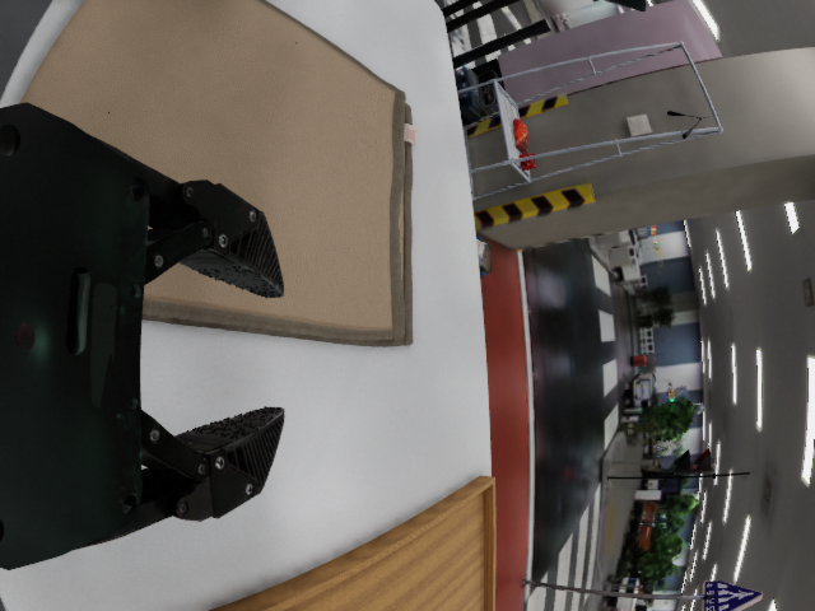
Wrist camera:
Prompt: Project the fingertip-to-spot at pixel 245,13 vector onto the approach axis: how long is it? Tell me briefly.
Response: Close to 0.021 m.

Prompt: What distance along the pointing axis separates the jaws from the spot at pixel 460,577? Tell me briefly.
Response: Roughly 0.296 m.

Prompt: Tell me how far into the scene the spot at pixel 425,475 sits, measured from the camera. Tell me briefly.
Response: Roughly 0.419 m from the viewpoint.

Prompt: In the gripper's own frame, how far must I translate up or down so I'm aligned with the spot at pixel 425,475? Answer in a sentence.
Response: The up/down move of the end effector in its own frame that lines it up with the spot at pixel 425,475 is 0.144 m down.

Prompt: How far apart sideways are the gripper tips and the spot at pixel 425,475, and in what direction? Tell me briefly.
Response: 0.058 m to the right, roughly.

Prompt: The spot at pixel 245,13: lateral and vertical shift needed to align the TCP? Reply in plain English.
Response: 0.091 m to the left and 0.313 m up in the gripper frame.

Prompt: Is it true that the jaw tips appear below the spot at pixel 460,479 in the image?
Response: No.

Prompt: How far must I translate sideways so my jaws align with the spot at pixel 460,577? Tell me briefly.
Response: 0.104 m to the right.

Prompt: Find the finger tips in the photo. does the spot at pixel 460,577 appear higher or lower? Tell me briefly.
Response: In the photo, the spot at pixel 460,577 appears lower than the finger tips.

